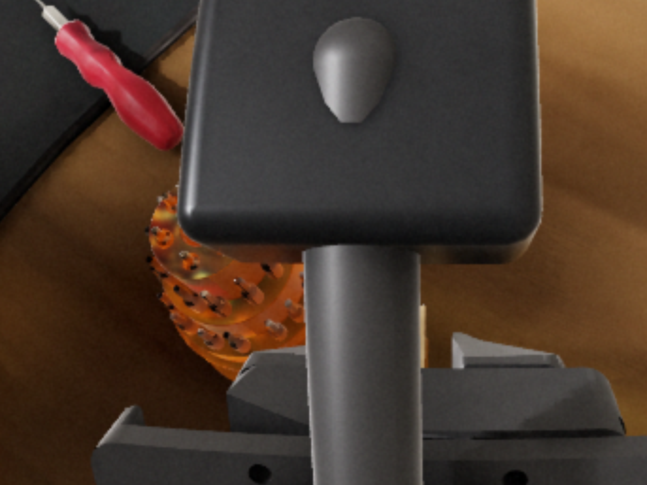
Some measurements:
nearest to cam (point 297,272|the red screwdriver seen at 159,131) - Point 297,272.
point 415,329 vs point 17,240 closest - Point 415,329.
distance from point 423,406 to the red screwdriver seen at 159,131 - 0.162 m.
depth reading for point 423,406 - 0.126 m.
dist point 197,48 to point 163,442 - 0.064 m.
depth at point 197,48 - 0.086 m.
point 163,442 distance from viewpoint - 0.117 m.
